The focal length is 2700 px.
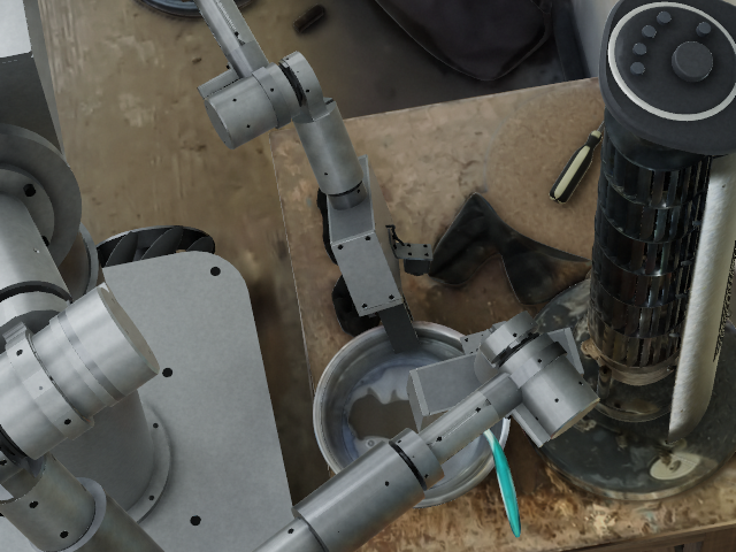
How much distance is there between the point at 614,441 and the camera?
2622mm

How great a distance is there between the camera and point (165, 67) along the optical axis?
367.6 cm

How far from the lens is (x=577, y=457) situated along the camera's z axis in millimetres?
2618

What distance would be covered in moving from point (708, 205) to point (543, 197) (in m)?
0.67

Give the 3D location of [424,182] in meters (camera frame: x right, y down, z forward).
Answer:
(0.058, -0.096, 2.762)

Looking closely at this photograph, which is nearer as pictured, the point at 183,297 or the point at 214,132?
the point at 183,297

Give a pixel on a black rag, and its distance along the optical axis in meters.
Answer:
(485,237), 2.714 meters

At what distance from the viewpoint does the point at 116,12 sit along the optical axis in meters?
3.71

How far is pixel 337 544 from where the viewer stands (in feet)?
7.12

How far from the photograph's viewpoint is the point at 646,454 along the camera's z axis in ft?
8.58

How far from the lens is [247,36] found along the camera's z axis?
246.3cm

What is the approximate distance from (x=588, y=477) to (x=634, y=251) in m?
0.43

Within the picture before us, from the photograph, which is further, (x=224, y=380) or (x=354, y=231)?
(x=224, y=380)

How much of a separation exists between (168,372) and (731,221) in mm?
1165

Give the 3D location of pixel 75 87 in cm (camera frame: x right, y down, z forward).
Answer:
(-39.7, -25.5, 366.7)

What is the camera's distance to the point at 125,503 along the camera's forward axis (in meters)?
3.08

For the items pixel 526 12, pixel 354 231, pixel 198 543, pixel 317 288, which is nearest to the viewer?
pixel 354 231

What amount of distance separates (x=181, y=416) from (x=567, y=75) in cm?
79.4
